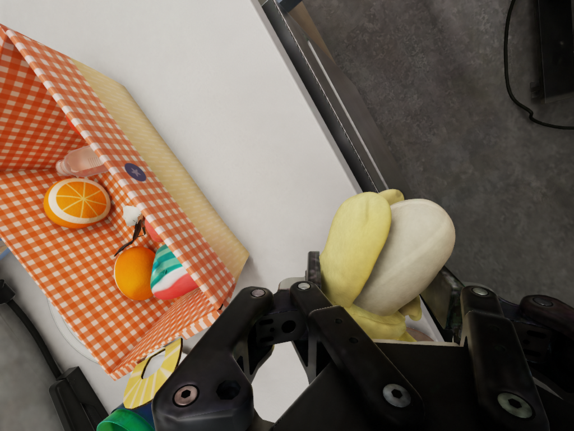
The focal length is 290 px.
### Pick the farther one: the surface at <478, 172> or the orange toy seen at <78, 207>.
the surface at <478, 172>

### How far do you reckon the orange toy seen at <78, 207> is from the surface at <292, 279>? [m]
about 0.286 metres

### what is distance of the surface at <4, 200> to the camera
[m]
about 0.295 metres

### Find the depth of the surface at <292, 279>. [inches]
about 5.3 inches

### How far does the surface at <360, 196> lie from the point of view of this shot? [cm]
about 13.0 centimetres

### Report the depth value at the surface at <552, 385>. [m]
about 0.099 metres

